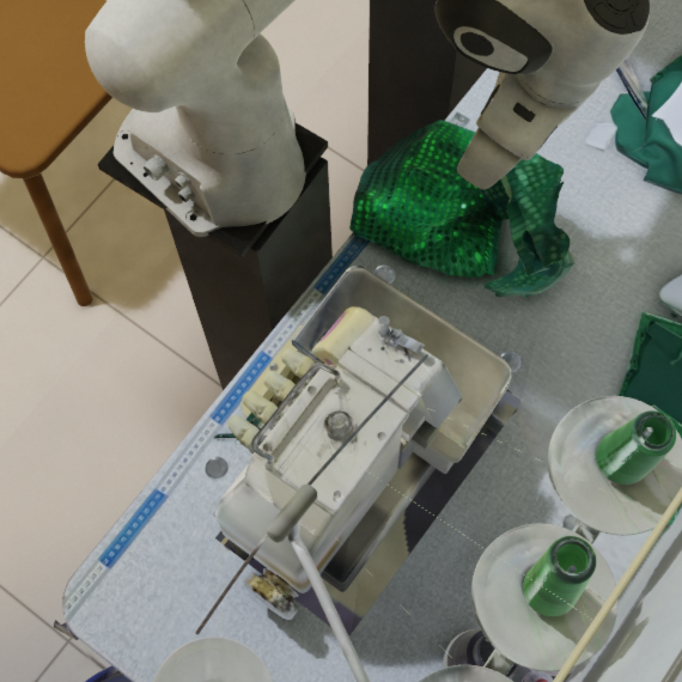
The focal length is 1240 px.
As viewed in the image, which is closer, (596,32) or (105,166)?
(596,32)

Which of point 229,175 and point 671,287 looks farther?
point 671,287

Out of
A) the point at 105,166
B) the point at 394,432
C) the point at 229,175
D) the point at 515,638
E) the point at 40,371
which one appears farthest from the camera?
the point at 40,371

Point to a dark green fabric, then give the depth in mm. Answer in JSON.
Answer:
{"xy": [626, 121], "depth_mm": 1551}

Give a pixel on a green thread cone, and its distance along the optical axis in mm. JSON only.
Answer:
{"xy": [567, 588], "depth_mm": 948}

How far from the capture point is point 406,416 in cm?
120.2

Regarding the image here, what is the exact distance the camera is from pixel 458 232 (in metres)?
1.470

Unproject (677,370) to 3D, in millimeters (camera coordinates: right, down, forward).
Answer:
(389, 34, 1430)

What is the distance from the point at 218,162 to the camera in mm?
1285

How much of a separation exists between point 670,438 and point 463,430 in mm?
348

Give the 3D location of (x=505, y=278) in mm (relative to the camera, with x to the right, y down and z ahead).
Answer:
(183, -70, 1382)

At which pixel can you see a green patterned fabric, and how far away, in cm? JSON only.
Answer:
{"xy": [534, 217], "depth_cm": 132.6}

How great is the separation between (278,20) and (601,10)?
1.559 metres

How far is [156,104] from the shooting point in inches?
42.17

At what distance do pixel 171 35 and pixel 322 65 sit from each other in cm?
147.3

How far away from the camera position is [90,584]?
1359mm

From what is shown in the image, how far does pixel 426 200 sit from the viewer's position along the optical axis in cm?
151.0

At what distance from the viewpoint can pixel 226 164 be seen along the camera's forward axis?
1.286 m

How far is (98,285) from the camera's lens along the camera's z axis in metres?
2.316

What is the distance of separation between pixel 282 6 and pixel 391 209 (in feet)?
1.420
